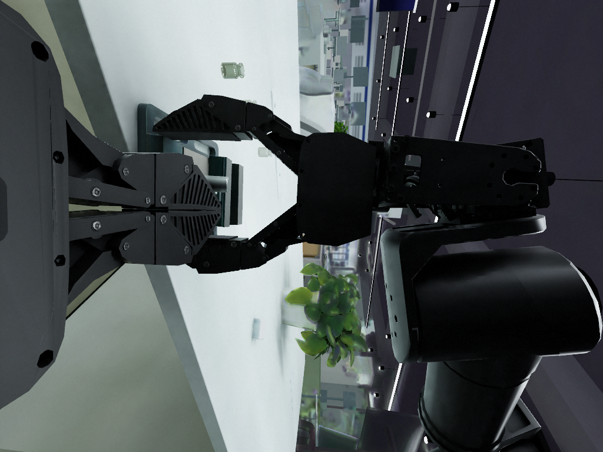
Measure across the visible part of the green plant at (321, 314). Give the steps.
Physical span ≈ 35.5 cm
Opposite edges: (315, 263), (328, 366)
Span in pixels = √((328 − 315)² + (366 − 263)²) = 104 px
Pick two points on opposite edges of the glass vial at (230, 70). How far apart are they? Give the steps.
Physical span ≈ 3.4 cm
Opposite edges: (220, 70), (244, 70)
Span in pixels = 244 − 220 = 24 px
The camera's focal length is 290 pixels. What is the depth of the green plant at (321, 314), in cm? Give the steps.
Depth = focal length × physical span ÷ span in pixels = 290 × 35.5 ÷ 104 = 99.0 cm
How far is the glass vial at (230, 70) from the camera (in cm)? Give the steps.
Depth = focal length × physical span ÷ span in pixels = 290 × 3.4 ÷ 24 = 41.1 cm
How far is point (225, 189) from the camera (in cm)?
19.2
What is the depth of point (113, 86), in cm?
21.4
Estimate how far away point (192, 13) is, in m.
0.324
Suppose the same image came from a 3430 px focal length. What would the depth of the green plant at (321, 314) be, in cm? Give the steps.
Depth = focal length × physical span ÷ span in pixels = 3430 × 35.5 ÷ 104 = 1170.8 cm
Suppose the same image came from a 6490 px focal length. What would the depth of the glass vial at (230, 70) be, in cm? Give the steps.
Depth = focal length × physical span ÷ span in pixels = 6490 × 3.4 ÷ 24 = 919.4 cm
